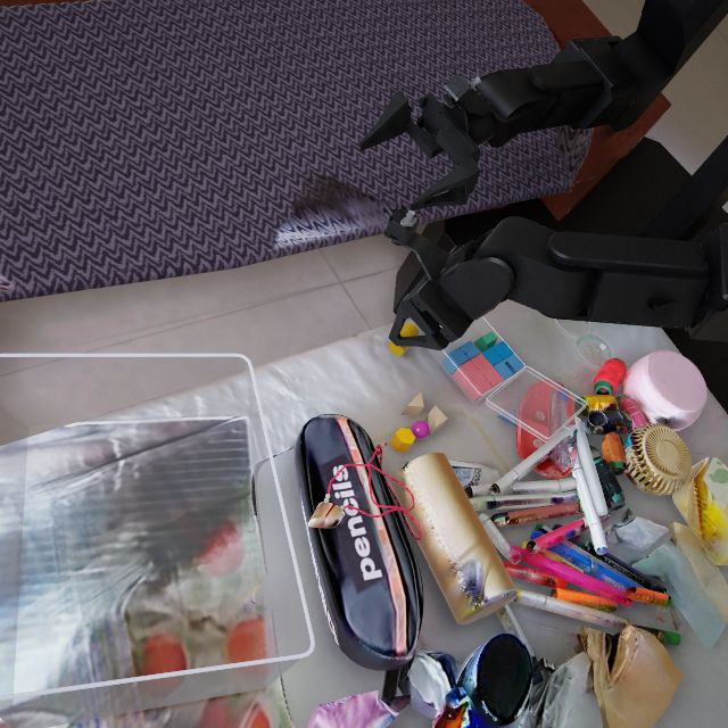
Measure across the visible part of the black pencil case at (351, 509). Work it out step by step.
Real size ~ 25.6 cm
Endpoints: (328, 414), (392, 669)
Apparent size = sqrt((392 - 328)**2 + (669 - 414)**2) = 263 px
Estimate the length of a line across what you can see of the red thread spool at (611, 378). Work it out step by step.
Real size ~ 3.3 cm
Endpoints: (598, 370), (622, 385)
Apparent size = sqrt((622 - 598)**2 + (385 - 370)**2) = 28 px
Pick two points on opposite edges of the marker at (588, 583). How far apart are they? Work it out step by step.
Real size ~ 9.7 cm
Endpoints: (549, 566), (633, 602)
Apparent size = sqrt((633 - 549)**2 + (602 - 566)**2) = 91 px
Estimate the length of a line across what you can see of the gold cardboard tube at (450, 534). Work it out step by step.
Real size ~ 16.4 cm
Endpoints: (413, 459), (491, 614)
Apparent size = sqrt((491 - 413)**2 + (614 - 459)**2) = 174 px
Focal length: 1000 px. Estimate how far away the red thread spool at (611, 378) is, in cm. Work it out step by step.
Distance from the camera = focal length * real size / apparent size = 1000 * 3.3 / 28 = 117.9 cm
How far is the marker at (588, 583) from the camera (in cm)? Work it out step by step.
Distance from the camera = focal length * real size / apparent size = 1000 * 9.7 / 91 = 106.6 cm
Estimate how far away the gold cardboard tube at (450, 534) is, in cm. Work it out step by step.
Distance from the camera = focal length * real size / apparent size = 1000 * 16.4 / 174 = 94.3 cm
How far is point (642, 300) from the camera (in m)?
0.960
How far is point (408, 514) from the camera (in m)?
0.967
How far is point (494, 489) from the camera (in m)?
1.059
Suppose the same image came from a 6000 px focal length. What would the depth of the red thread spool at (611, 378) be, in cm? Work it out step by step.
Distance from the camera = focal length * real size / apparent size = 6000 * 3.3 / 28 = 707.1 cm
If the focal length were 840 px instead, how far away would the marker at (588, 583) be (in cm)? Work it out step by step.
Distance from the camera = focal length * real size / apparent size = 840 * 9.7 / 91 = 89.5 cm
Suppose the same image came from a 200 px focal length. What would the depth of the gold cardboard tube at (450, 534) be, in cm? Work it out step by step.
Distance from the camera = focal length * real size / apparent size = 200 * 16.4 / 174 = 18.9 cm
